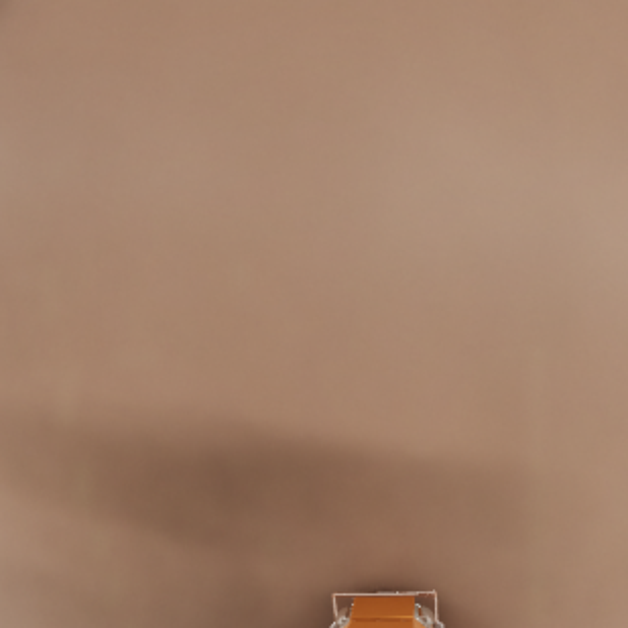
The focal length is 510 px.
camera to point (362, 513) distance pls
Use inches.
5.1 inches

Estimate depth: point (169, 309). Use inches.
5.4 inches

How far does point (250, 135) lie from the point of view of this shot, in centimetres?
13.0 centimetres

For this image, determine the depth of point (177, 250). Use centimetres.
13.6 centimetres

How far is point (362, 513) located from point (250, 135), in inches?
4.2 inches

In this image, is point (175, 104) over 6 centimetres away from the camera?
Yes

